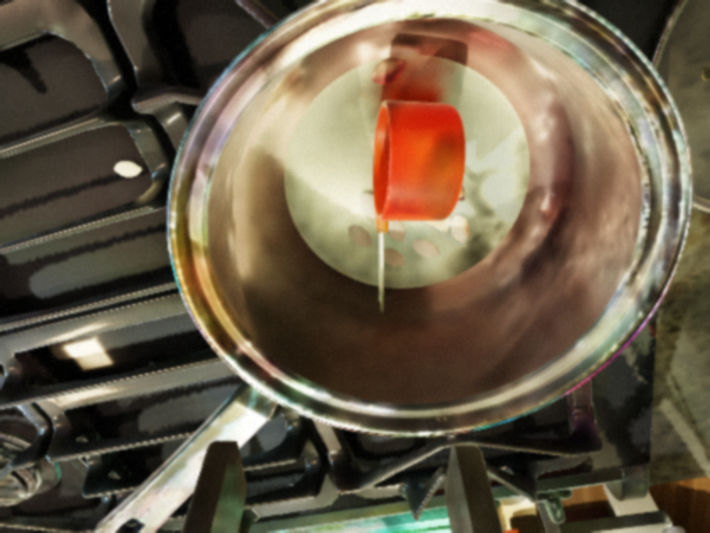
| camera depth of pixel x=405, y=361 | 0.241 m |
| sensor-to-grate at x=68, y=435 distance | 0.390 m |
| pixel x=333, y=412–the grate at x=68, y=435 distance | 0.302 m |
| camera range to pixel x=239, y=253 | 0.211 m |
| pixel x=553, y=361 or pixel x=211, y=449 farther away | pixel x=553, y=361 |
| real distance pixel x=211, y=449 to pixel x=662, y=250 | 0.163 m |
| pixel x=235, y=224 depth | 0.208 m |
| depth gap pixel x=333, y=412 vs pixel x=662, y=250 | 0.046 m |
